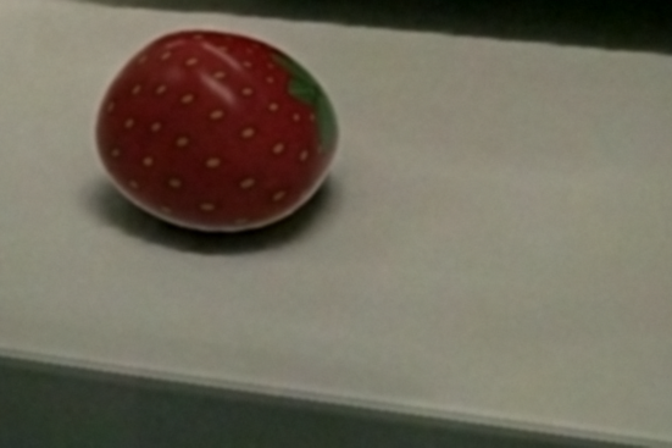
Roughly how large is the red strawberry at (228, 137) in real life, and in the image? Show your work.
Actual size ≈ 4.4 cm
Endpoints: (112, 79), (320, 183)
Apparent size = sqrt((320 - 112)^2 + (183 - 79)^2) = 233 px
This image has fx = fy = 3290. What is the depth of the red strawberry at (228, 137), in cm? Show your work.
Distance = focal length * actual size / apparent size = 3290 * 4.4 / 233 = 62.1 cm
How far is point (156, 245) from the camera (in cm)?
61.6
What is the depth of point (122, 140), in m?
0.616
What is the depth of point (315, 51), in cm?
71.5
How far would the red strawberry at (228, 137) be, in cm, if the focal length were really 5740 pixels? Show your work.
Distance = focal length * actual size / apparent size = 5740 * 4.4 / 233 = 108.4 cm
